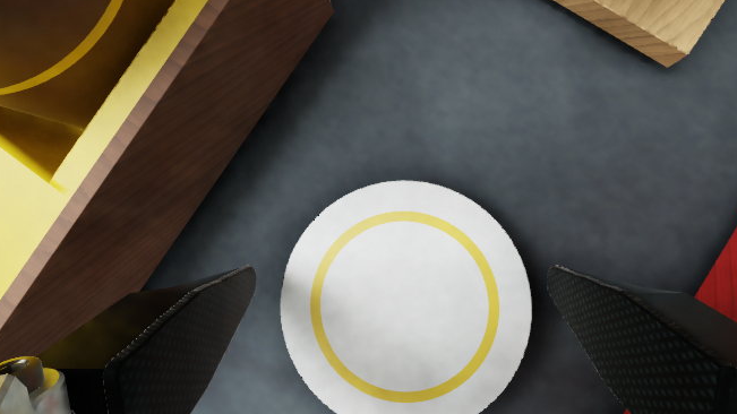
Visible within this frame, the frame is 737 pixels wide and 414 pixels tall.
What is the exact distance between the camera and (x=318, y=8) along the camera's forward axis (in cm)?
12.4

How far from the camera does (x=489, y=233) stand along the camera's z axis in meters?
0.115

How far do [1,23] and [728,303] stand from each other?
0.171 m

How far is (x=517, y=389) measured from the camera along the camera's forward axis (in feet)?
0.421

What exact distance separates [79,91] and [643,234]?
0.529 ft

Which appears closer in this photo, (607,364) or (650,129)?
(607,364)

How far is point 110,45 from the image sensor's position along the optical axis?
0.089 metres

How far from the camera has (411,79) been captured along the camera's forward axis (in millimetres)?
138

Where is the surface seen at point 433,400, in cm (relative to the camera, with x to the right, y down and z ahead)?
(1.8, 5.4, 11.3)

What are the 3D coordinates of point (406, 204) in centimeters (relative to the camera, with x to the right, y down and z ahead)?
(1.1, -0.1, 11.8)

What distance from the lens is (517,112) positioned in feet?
0.441

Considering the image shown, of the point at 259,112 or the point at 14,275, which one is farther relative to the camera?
the point at 259,112

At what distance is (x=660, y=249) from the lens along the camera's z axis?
0.415 feet

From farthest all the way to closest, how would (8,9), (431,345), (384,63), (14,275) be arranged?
(384,63) > (431,345) > (14,275) > (8,9)

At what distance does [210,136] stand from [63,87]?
3.4 cm

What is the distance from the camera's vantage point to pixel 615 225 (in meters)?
0.129

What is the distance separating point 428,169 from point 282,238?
0.055 m
